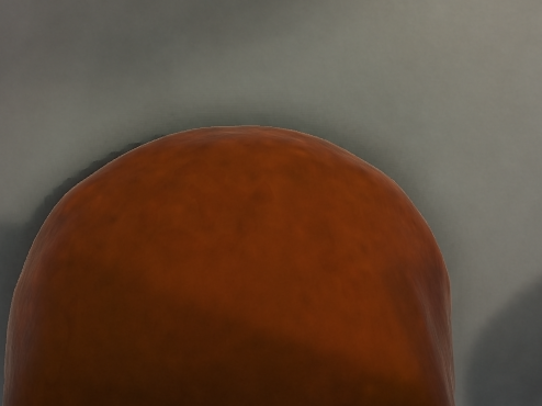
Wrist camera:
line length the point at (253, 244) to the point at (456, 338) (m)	0.082
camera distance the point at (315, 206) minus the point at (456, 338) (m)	-0.052
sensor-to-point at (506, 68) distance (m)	0.126
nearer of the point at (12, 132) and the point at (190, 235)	point at (190, 235)
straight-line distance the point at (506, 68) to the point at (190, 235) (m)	0.078
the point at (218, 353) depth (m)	0.078
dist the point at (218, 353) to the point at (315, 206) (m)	0.031
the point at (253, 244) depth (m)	0.089
